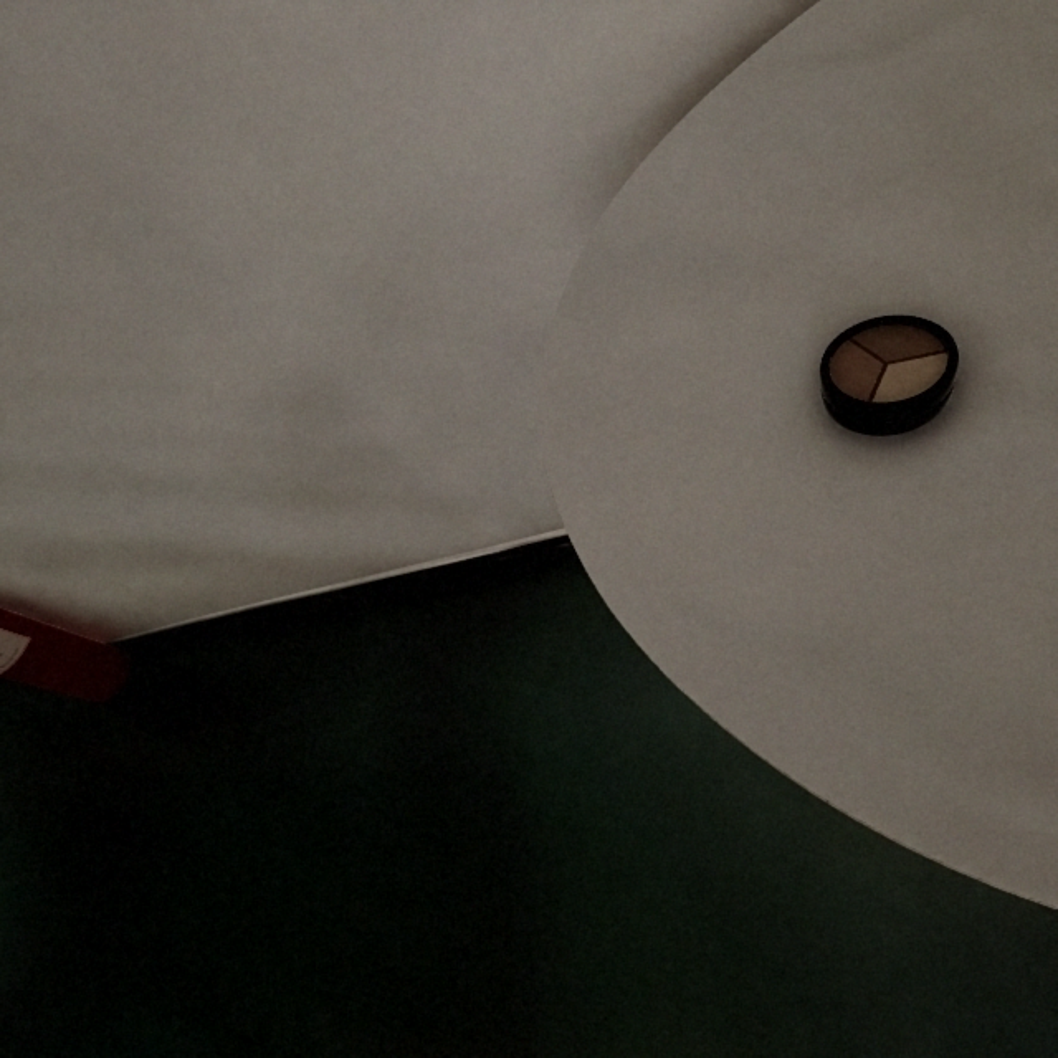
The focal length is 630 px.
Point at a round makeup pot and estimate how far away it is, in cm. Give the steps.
Pixel: (875, 367)
Edges: (889, 316), (889, 434)
Apparent span = 434 − 316 = 118 px
True span ≈ 5.2 cm
Distance from the camera = focal length × true span ÷ apparent span = 630 × 5.2 ÷ 118 = 27.8 cm
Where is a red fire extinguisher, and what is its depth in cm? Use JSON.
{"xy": [40, 660], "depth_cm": 135.6}
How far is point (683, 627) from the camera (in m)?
0.259
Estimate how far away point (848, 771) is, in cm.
21.2
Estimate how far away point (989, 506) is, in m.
0.234
